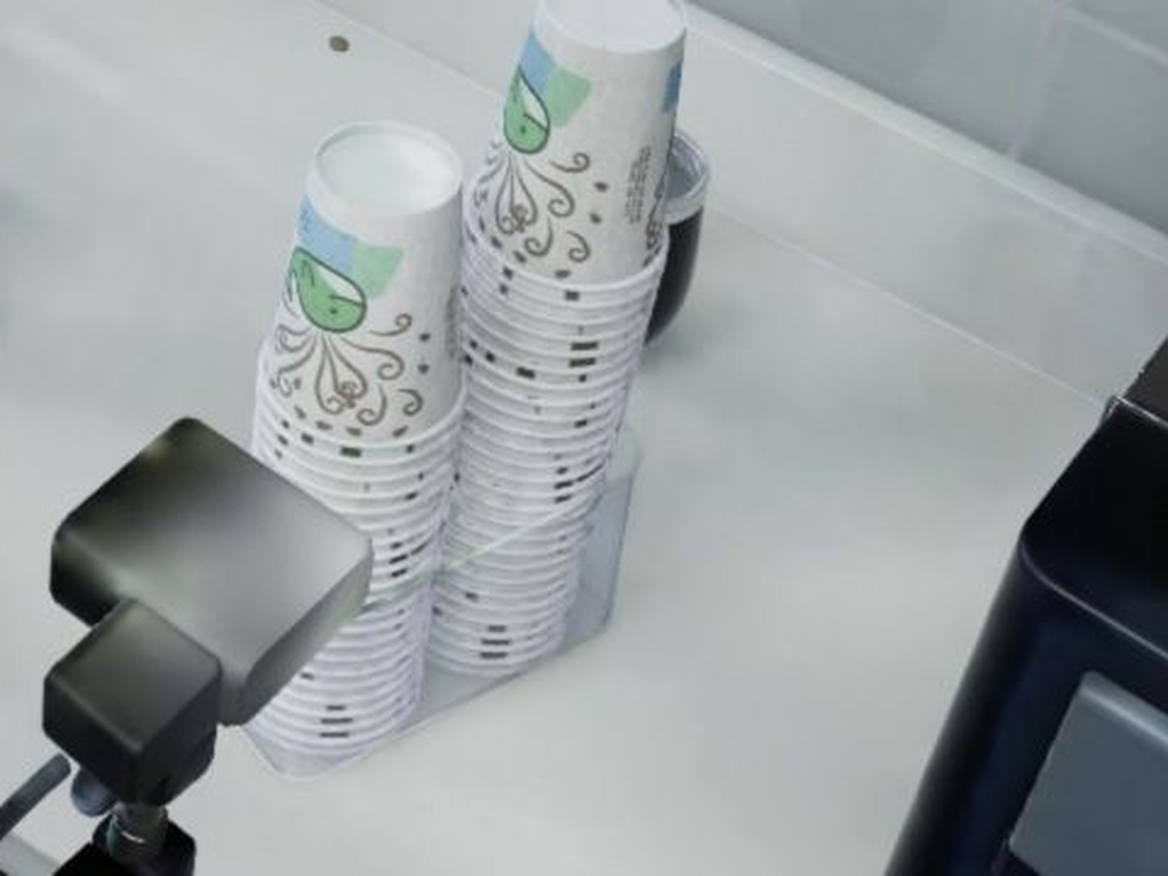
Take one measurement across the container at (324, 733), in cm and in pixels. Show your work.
Physical span ≈ 20.2 cm
Opposite edges: (272, 768), (627, 517)
Apparent span = √((627 − 272)² + (768 − 517)²) = 435 px
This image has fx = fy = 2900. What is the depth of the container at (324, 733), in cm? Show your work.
Depth = focal length × physical span ÷ apparent span = 2900 × 20.2 ÷ 435 = 134.7 cm
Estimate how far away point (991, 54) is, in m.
1.517
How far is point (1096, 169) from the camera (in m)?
1.521
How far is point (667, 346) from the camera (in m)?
1.565
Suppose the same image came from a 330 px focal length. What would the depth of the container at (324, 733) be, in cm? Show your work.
Depth = focal length × physical span ÷ apparent span = 330 × 20.2 ÷ 435 = 15.3 cm
